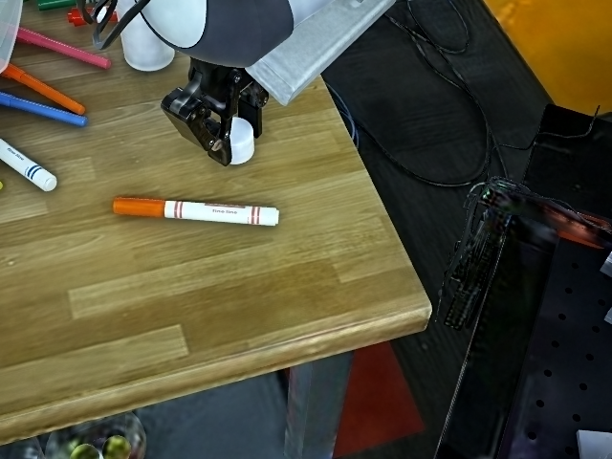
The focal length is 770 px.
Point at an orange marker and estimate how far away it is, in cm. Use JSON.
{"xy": [26, 78], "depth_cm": 72.8}
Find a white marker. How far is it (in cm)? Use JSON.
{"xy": [30, 171], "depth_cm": 65.6}
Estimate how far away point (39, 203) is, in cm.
65.4
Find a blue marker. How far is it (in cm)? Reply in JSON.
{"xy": [64, 118], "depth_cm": 70.3}
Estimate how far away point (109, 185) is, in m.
0.67
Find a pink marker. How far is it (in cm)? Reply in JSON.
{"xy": [78, 53], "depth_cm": 75.4}
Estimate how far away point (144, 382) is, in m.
0.56
